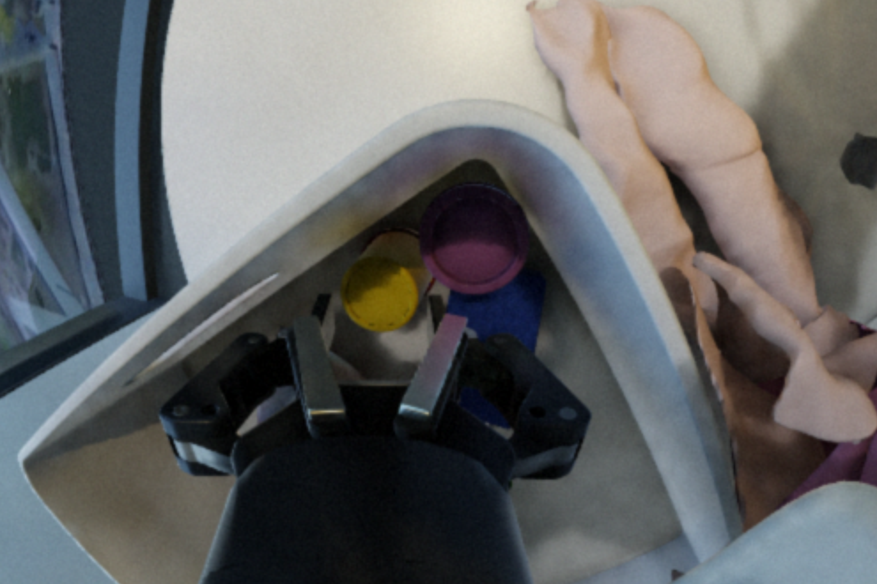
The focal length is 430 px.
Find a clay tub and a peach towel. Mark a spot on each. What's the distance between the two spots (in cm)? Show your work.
Clay tub: at (371, 289), depth: about 19.2 cm
Peach towel: at (628, 82), depth: about 18.8 cm
Gap across the image: about 16.9 cm
Depth gap = 19.2 - 18.8 = 0.4 cm
Total distance = sqrt(gap across the image^2 + depth gap^2) = sqrt(16.9^2 + 0.4^2) = 16.9 cm
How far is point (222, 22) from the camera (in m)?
0.235
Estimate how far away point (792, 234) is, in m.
0.158
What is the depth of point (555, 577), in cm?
28.7
